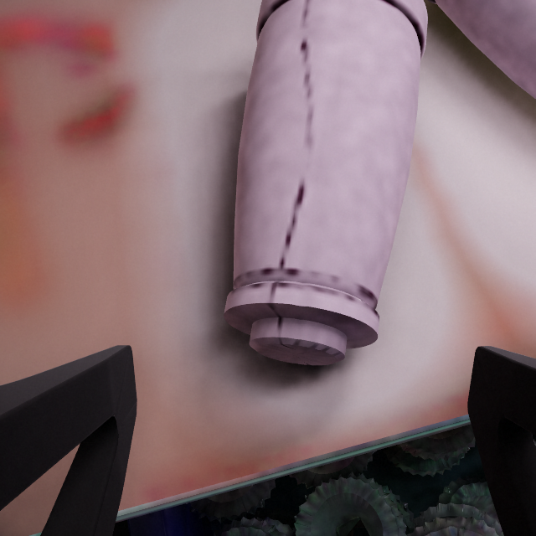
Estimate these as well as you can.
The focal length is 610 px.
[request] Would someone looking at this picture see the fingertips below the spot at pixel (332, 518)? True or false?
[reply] false
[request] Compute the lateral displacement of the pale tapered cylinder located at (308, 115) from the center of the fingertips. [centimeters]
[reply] right by 0.3 cm
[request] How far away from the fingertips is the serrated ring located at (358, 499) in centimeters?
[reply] 27.5 cm
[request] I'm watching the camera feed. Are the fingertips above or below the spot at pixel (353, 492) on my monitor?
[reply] above
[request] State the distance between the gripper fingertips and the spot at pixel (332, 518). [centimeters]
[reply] 28.7 cm
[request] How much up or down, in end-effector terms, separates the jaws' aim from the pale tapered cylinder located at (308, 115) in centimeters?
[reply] up by 4.1 cm
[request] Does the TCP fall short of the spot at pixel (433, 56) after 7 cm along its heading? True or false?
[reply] true
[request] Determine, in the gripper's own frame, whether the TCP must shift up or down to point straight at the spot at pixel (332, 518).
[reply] down
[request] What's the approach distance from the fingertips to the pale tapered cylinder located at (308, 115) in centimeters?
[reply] 5.2 cm
